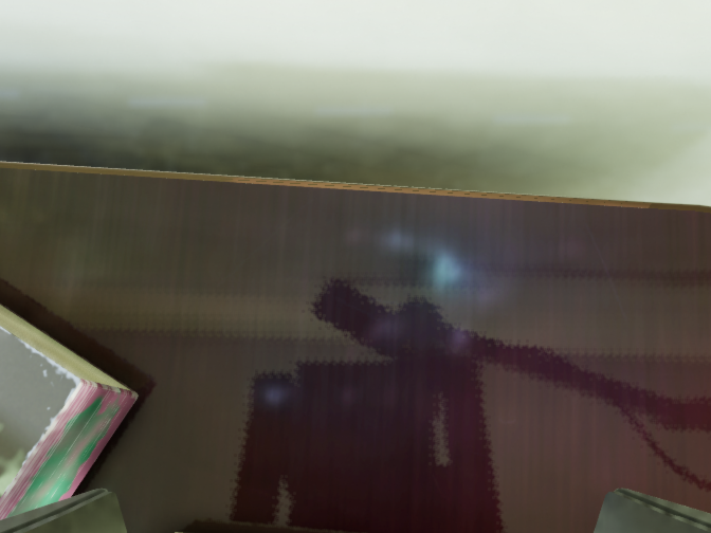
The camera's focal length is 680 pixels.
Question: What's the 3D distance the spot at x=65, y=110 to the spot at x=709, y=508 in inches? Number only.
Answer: 9.7

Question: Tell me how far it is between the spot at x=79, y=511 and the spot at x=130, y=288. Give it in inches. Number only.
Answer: 4.2

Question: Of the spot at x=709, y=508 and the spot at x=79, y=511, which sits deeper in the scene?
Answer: spot at x=709, y=508

